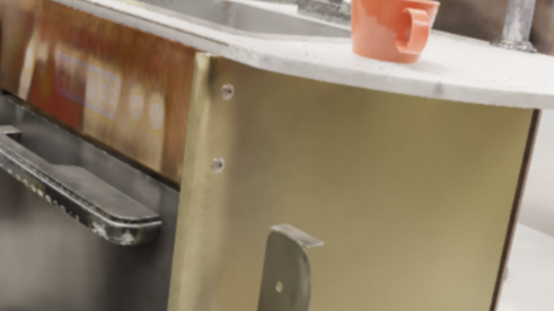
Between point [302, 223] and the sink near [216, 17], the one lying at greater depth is the sink near [216, 17].
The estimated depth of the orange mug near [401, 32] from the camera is 19.5 inches.
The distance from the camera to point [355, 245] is 25.0 inches.
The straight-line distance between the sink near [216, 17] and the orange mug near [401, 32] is 12.9 inches.
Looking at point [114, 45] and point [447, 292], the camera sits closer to point [114, 45].
